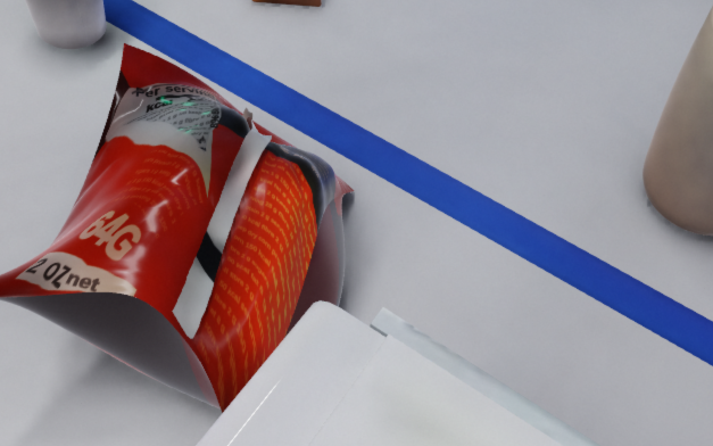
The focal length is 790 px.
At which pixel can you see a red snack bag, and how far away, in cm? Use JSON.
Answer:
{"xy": [165, 280], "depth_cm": 26.3}

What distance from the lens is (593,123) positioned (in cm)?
44.8

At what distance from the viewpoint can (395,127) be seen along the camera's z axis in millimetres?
427

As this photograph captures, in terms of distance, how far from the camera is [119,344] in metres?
0.28

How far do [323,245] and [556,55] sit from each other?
0.24m

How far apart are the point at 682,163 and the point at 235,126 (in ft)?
0.70

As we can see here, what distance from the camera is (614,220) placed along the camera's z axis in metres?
0.41

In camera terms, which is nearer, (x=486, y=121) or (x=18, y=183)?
(x=18, y=183)

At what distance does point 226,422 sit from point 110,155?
173mm

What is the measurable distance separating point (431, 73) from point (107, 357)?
0.24 metres

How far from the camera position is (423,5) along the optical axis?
1.628 ft

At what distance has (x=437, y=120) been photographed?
43.5 centimetres

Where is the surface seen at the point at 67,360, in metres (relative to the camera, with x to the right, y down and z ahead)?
(-0.118, 0.056, 0.322)

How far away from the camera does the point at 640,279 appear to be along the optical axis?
385 millimetres

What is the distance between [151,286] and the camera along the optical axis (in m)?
0.26

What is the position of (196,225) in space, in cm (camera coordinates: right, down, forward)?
(-5.6, 0.1, 27.7)

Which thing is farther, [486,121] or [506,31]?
[506,31]

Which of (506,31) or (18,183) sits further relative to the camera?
(506,31)
